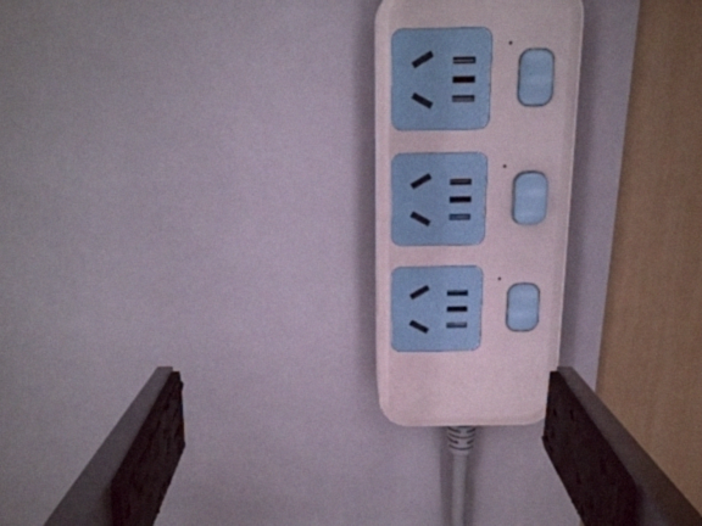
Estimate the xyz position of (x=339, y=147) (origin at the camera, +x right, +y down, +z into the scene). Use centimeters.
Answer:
(-0.5, -4.5, 27.7)

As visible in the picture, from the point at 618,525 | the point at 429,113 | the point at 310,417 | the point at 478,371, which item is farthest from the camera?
the point at 310,417

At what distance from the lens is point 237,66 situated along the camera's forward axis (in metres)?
0.27

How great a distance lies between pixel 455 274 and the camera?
0.26 m

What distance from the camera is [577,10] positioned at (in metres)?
0.24

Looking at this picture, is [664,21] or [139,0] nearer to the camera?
[139,0]

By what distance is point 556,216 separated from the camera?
256 mm

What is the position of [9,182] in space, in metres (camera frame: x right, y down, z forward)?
(-0.135, -0.032, 0.279)

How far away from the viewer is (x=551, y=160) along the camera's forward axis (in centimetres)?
25.0

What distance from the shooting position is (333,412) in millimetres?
308

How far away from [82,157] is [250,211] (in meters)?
0.07

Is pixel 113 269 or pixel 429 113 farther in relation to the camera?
pixel 113 269

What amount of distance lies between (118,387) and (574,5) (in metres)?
0.23

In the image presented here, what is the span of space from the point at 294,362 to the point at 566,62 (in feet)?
0.52

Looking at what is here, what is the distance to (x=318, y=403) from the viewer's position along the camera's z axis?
307mm

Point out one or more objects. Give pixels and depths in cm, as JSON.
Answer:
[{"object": "white power strip", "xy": [445, 179], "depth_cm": 25.2}, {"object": "grey power cord", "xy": [456, 487], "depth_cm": 30.1}]

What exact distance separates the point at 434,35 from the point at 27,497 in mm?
264

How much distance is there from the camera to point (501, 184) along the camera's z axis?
9.94 inches
